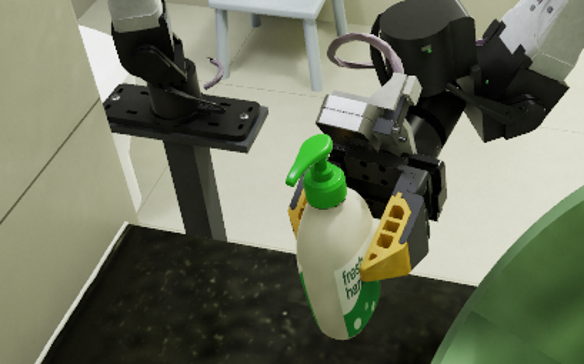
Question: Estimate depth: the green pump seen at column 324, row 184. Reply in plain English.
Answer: I'd say 50.4 centimeters.

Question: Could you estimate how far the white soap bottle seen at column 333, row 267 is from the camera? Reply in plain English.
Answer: Maybe 52.5 centimeters.

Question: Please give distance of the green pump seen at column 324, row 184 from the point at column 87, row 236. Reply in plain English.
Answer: Close to 37.9 centimeters.

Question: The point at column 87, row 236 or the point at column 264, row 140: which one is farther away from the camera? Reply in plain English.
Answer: The point at column 264, row 140 is farther.

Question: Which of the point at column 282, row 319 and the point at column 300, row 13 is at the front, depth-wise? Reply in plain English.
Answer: The closer one is the point at column 282, row 319.

